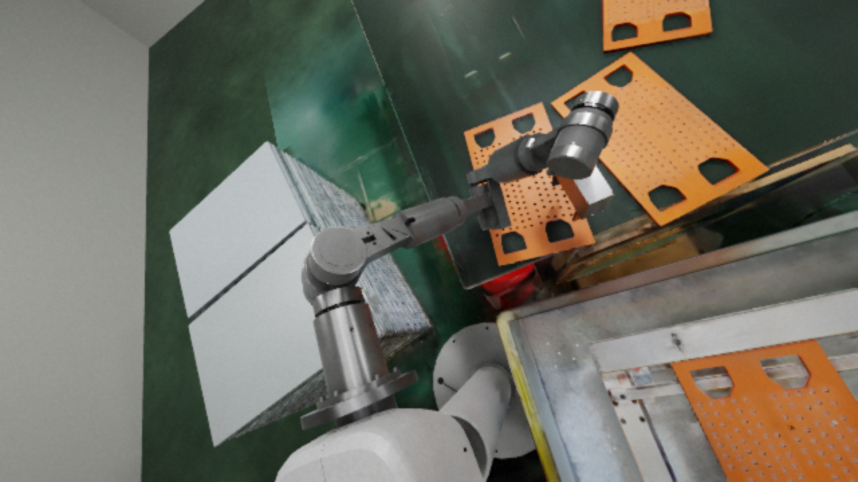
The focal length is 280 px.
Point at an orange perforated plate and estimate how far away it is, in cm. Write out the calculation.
Location: (644, 149)
Endpoints: (600, 71), (714, 199)
Span in pixels = sqrt((714 - 600)**2 + (199 - 71)**2) = 171 px
True span ~ 44.4 cm
Depth = focal length * true span / span in pixels = 280 * 44.4 / 171 = 72.7 cm
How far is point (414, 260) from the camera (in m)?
1.724
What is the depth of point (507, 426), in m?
1.113
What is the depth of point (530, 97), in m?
0.865
